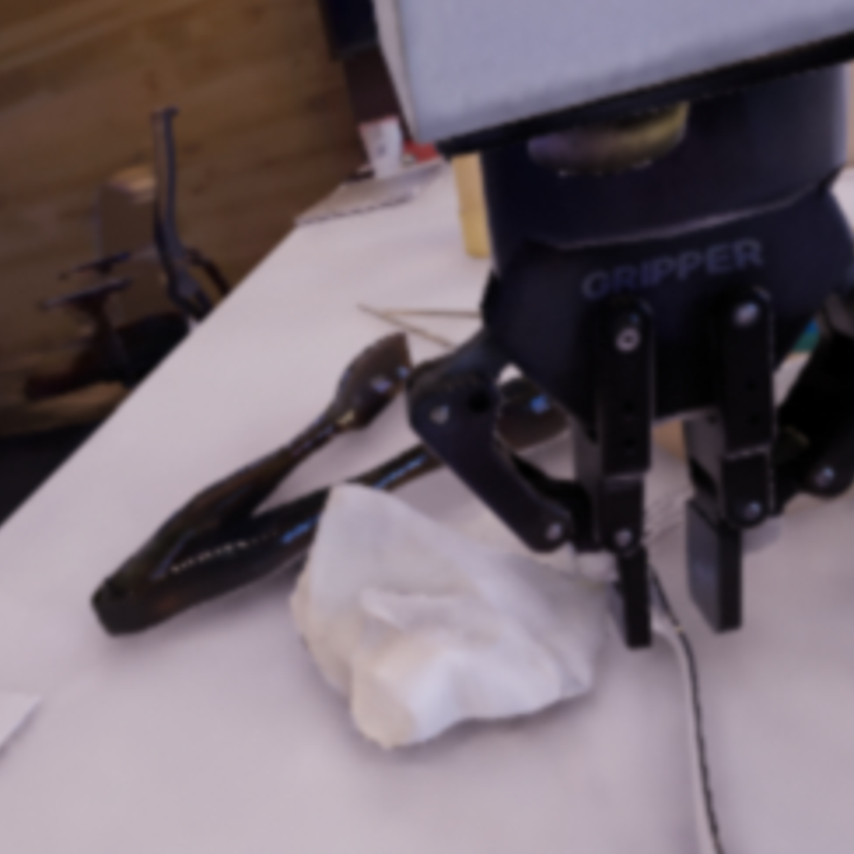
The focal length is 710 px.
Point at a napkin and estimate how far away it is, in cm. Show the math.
Position in the image: (400, 635)
Endpoints: (290, 600), (594, 658)
Span in pixels = √((594 - 290)² + (658 - 600)²) = 309 px
Actual span ≈ 10.6 cm
Distance = focal length × actual span / span in pixels = 710 × 10.6 / 309 = 24.4 cm
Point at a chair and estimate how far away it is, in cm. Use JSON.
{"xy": [106, 348], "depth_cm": 186.8}
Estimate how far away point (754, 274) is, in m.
0.16
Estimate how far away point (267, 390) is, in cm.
55.0
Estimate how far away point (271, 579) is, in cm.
32.0
